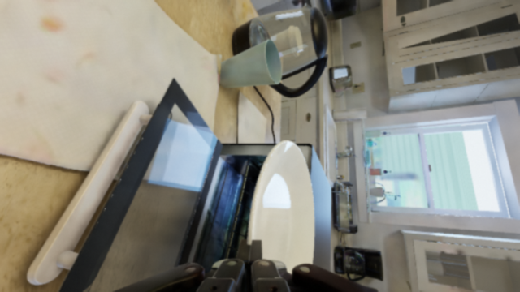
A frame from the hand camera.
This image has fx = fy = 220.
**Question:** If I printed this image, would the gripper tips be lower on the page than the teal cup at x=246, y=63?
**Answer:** yes

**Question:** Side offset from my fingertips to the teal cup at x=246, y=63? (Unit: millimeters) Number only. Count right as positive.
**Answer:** -21

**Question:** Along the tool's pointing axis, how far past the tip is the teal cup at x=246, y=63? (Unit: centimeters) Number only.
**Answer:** 26.5

